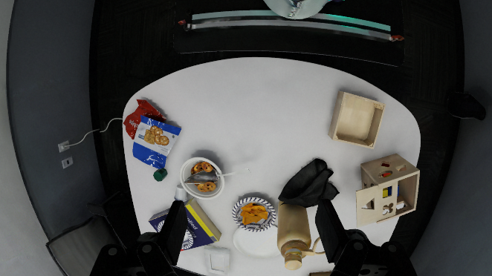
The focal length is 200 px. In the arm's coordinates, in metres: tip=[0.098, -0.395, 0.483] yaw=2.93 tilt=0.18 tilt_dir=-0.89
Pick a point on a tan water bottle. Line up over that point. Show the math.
Tan water bottle: at (300, 228)
Going straight down, the gripper lands at: (272, 109)
Error right in the picture ≈ 0.089 m
Error up in the picture ≈ -0.267 m
Picture right, in the arm's axes = (cos(yaw), sin(yaw)) = (cos(2.93), sin(2.93)) = (-0.978, 0.210)
Picture up, in the arm's axes = (-sin(yaw), cos(yaw)) = (-0.210, -0.978)
Move = error right × picture right + error up × picture up = 0.089 × (-0.978, 0.210) + (-0.267) × (-0.210, -0.978) = (-0.031, 0.280) m
New position = tip + move = (0.098, -0.395) + (-0.031, 0.280) = (0.067, -0.115) m
Distance to move = √((-0.031)² + 0.280²) = 0.282 m
Lined up before moving (within 0.02 m)? 0.282 ≥ 0.02, so no
